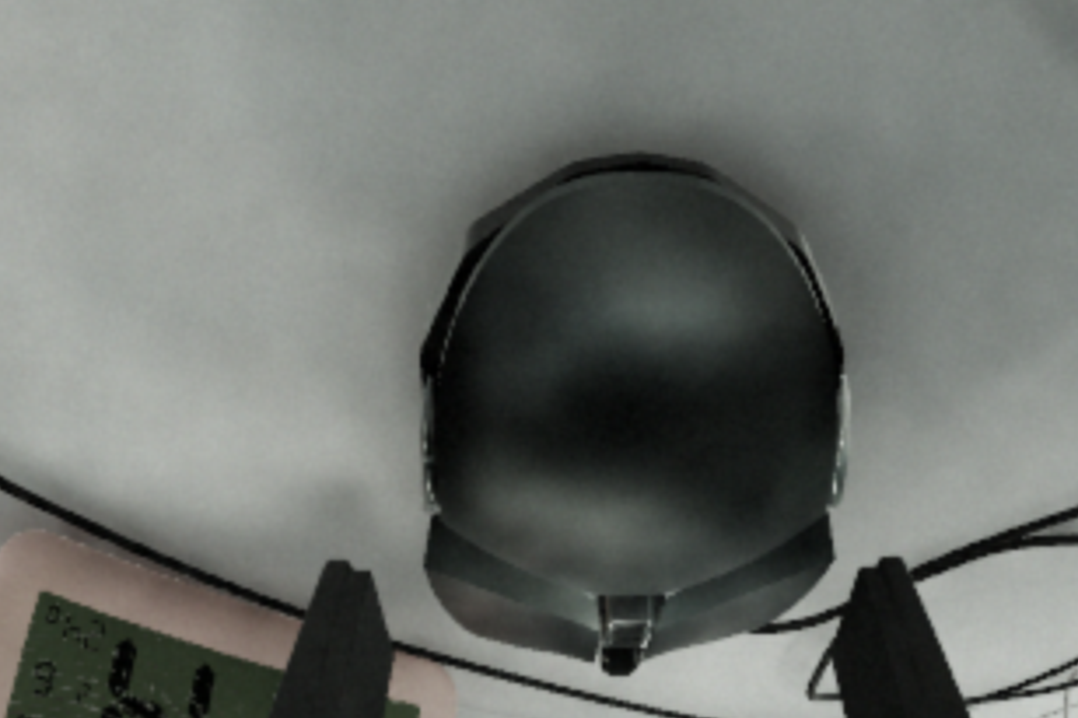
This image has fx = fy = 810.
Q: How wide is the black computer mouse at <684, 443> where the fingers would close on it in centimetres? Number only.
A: 5.3
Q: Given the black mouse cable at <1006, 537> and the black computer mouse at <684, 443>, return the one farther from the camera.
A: black mouse cable
